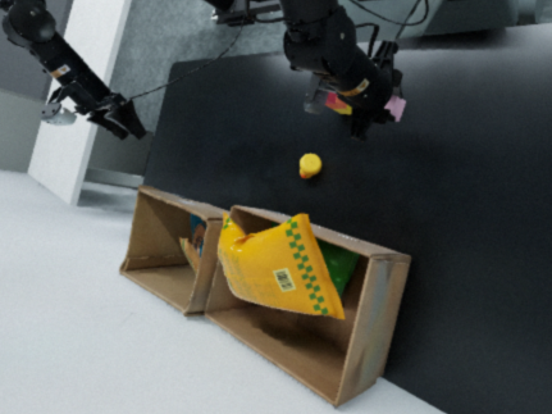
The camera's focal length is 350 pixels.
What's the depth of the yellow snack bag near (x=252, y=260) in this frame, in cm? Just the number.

51.4

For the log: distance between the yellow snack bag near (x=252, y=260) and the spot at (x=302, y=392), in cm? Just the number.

19.8

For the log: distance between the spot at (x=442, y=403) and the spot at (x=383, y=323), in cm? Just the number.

14.4

